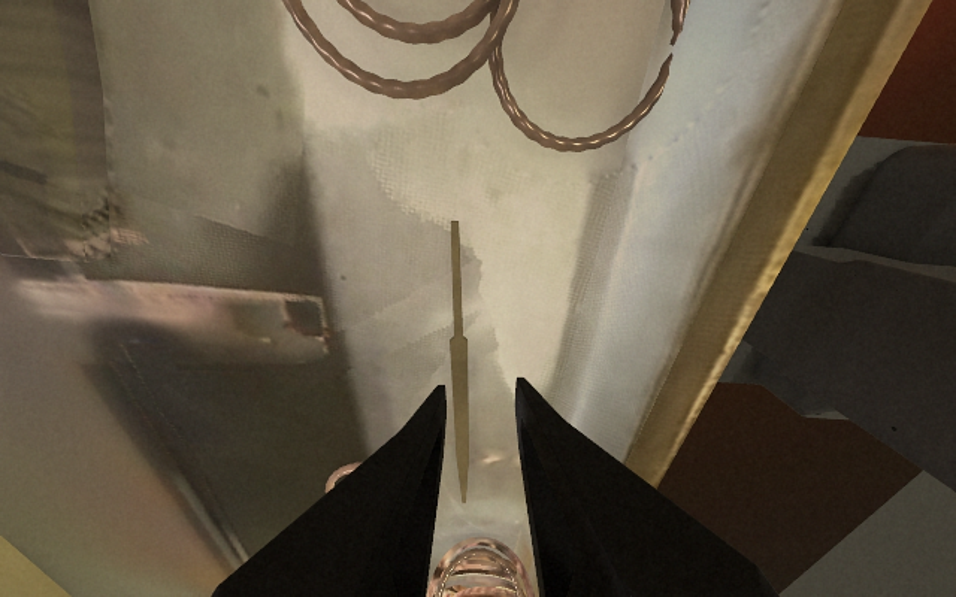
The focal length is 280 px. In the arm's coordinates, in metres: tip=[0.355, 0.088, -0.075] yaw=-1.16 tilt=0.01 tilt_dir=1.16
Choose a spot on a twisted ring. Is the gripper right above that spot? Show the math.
Twisted ring: pixel (498, 24)
Where the gripper would land: (480, 354)
Error right in the picture ≈ 0.004 m
Error up in the picture ≈ 0.113 m
Picture right, in the arm's axes = (cos(yaw), sin(yaw)) = (cos(-1.16), sin(-1.16)) = (0.399, -0.917)
Picture up, in the arm's axes = (-sin(yaw), cos(yaw)) = (0.917, 0.399)
Move = error right · picture right + error up · picture up = 0.004 · (0.399, -0.917) + 0.113 · (0.917, 0.399) = (0.105, 0.041) m
New position = tip + move = (0.355, 0.088) + (0.105, 0.041) = (0.460, 0.129) m
Length of the move = √(0.105² + 0.041²) = 0.113 m
Lined up (within 0.02 m)? 0.113 ≥ 0.02, so no
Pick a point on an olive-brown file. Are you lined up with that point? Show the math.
Olive-brown file: pixel (457, 354)
Where the gripper would land: (480, 354)
Error right in the picture ≈ -0.010 m
Error up in the picture ≈ 0.003 m
Picture right, in the arm's axes = (cos(yaw), sin(yaw)) = (cos(-1.16), sin(-1.16)) = (0.399, -0.917)
Picture up, in the arm's axes = (-sin(yaw), cos(yaw)) = (0.917, 0.399)
Move = error right · picture right + error up · picture up = -0.010 · (0.399, -0.917) + 0.003 · (0.917, 0.399) = (-0.001, 0.010) m
New position = tip + move = (0.355, 0.088) + (-0.001, 0.010) = (0.354, 0.098) m
Length of the move = √((-0.001)² + 0.010²) = 0.010 m
Lined up (within 0.02 m)? 0.010 < 0.02, so yes
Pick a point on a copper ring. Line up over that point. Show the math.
Copper ring: pixel (508, 552)
Where the gripper would land: (480, 354)
Error right in the picture ≈ 0.019 m
Error up in the picture ≈ -0.154 m
Picture right, in the arm's axes = (cos(yaw), sin(yaw)) = (cos(-1.16), sin(-1.16)) = (0.399, -0.917)
Picture up, in the arm's axes = (-sin(yaw), cos(yaw)) = (0.917, 0.399)
Move = error right · picture right + error up · picture up = 0.019 · (0.399, -0.917) + (-0.154) · (0.917, 0.399) = (-0.134, -0.079) m
New position = tip + move = (0.355, 0.088) + (-0.134, -0.079) = (0.221, 0.009) m
Length of the move = √((-0.134)² + (-0.079)²) = 0.156 m
Lined up to begin with (within 0.02 m)? 0.156 ≥ 0.02, so no
